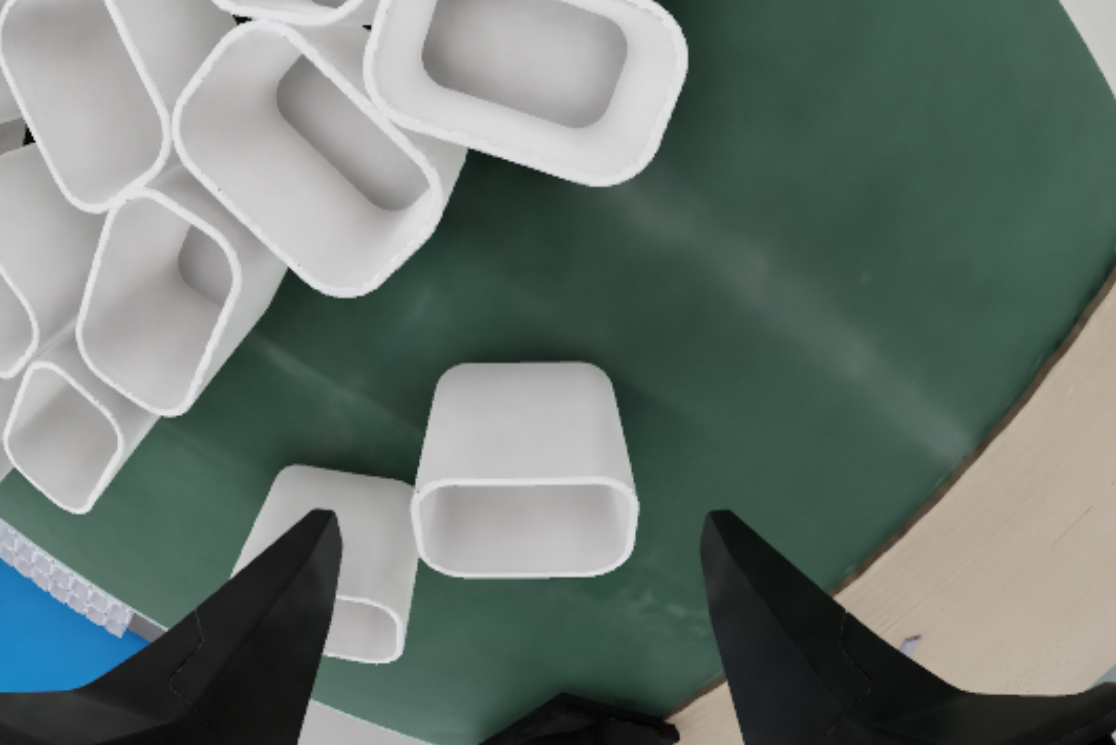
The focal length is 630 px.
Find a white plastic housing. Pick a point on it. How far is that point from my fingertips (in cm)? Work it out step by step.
Where the fingertips would meet: at (520, 537), depth ≈ 10.9 cm
White plastic housing: at (504, 456), depth ≈ 11.4 cm
Forward = object depth - fingertip depth = 11.4 - 10.9 = 0.5 cm
Right of the fingertips ≈ -0.3 cm
Down from the fingertips ≈ -1.4 cm
Straight-line distance = √(forward² + right² + down²) = √(0.5² + (-0.3)² + (-1.4)²) = 1.5 cm
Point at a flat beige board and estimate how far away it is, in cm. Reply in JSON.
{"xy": [1106, 481], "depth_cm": 16.7}
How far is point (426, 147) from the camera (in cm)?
9.0
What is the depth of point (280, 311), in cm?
14.1
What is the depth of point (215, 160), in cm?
9.0
